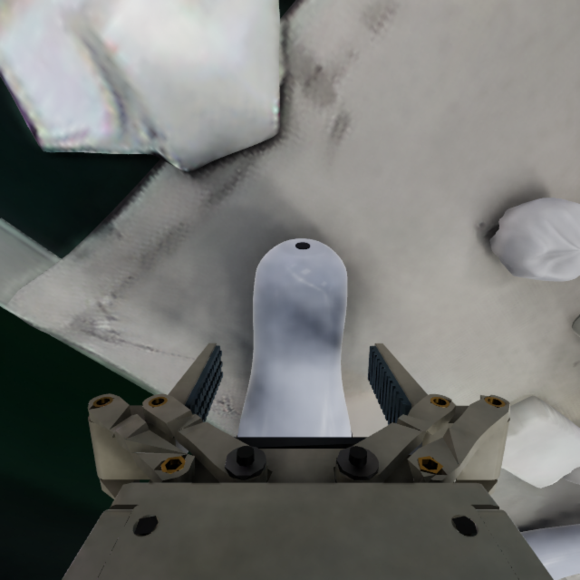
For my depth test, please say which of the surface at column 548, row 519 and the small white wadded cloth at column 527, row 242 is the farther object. The surface at column 548, row 519 is further.
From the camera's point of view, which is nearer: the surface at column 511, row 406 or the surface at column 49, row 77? the surface at column 49, row 77
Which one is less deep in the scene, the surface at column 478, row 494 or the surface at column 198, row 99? Should be the surface at column 478, row 494.
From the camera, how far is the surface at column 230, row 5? Roughly 4.7in.
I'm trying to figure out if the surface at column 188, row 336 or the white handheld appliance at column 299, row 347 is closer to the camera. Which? Pretty sure it's the white handheld appliance at column 299, row 347.
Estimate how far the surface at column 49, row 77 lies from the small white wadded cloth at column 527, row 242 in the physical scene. ~8.2in
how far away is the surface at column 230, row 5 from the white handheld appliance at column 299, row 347 I'd say 5.3in.
